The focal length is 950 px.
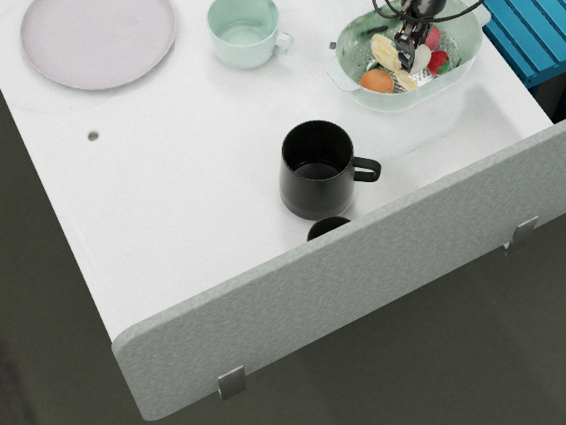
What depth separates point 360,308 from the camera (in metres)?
1.417

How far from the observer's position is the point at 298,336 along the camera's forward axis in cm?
138.4

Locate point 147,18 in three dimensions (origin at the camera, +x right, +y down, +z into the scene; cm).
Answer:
(-24.4, -34.9, 172.4)

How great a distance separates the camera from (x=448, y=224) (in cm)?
130.9

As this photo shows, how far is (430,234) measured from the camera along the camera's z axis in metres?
1.306

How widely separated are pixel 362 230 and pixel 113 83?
2.176ft

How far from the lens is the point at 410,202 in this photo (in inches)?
46.65

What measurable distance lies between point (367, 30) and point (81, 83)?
1.651 ft

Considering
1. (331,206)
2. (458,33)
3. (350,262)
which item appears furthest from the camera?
(458,33)

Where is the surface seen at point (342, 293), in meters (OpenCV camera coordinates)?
(0.083, 0.111, 1.326)

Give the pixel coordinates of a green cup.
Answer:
(251, 13)

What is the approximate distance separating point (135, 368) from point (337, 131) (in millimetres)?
508

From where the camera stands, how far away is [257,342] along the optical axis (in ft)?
4.326

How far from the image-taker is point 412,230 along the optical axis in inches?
49.61

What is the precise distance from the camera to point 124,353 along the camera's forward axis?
3.699 ft

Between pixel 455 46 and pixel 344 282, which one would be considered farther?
pixel 455 46

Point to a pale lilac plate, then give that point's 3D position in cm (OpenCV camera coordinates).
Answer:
(89, 28), at (-34.5, -32.8, 171.1)

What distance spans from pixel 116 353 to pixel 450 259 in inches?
21.66

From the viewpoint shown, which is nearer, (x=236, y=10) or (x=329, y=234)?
(x=329, y=234)
